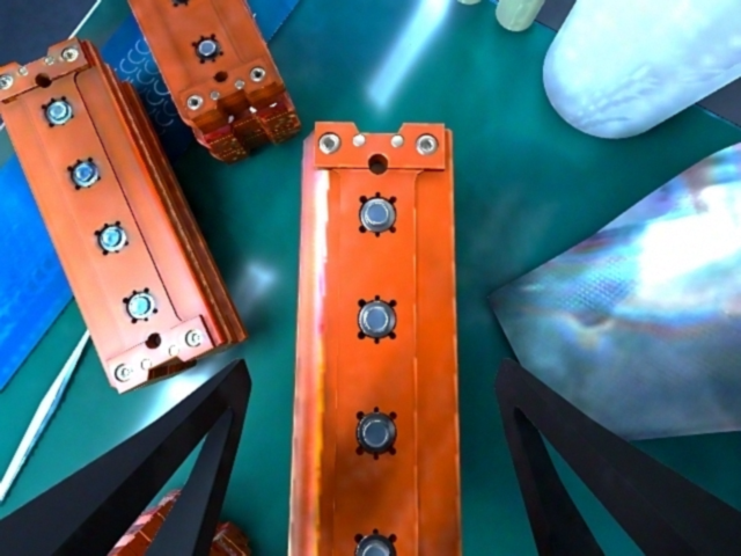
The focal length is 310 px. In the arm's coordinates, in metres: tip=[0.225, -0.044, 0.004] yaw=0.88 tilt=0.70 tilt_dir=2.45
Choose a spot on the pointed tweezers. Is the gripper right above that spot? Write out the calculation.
Pointed tweezers: at (10, 475)
Going straight down, the gripper lands at: (373, 368)
Error right in the image ≈ -0.220 m
Error up in the image ≈ -0.079 m
Image right, in the arm's axes = (cos(yaw), sin(yaw)) = (cos(0.88), sin(0.88)) = (0.637, 0.771)
Image up, in the arm's axes = (-sin(yaw), cos(yaw)) = (-0.771, 0.637)
Move = error right * image right + error up * image up = -0.220 * (0.637, 0.771) + (-0.079) * (-0.771, 0.637) = (-0.079, -0.220) m
New position = tip + move = (0.225, -0.044) + (-0.079, -0.220) = (0.146, -0.264) m
Distance to move = sqrt((-0.079)^2 + (-0.220)^2) = 0.234 m
Lined up (within 0.02 m)? 0.234 >= 0.02, so no
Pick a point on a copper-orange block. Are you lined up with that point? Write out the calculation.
Copper-orange block: at (217, 51)
Going straight down, the gripper lands at: (373, 368)
Error right in the image ≈ -0.089 m
Error up in the image ≈ 0.168 m
Image right, in the arm's axes = (cos(yaw), sin(yaw)) = (cos(0.88), sin(0.88)) = (0.637, 0.771)
Image up, in the arm's axes = (-sin(yaw), cos(yaw)) = (-0.771, 0.637)
Move = error right * image right + error up * image up = -0.089 * (0.637, 0.771) + 0.168 * (-0.771, 0.637) = (-0.186, 0.038) m
New position = tip + move = (0.225, -0.044) + (-0.186, 0.038) = (0.039, -0.006) m
Distance to move = sqrt((-0.186)^2 + 0.038^2) = 0.190 m
Lined up (within 0.02 m)? 0.190 >= 0.02, so no
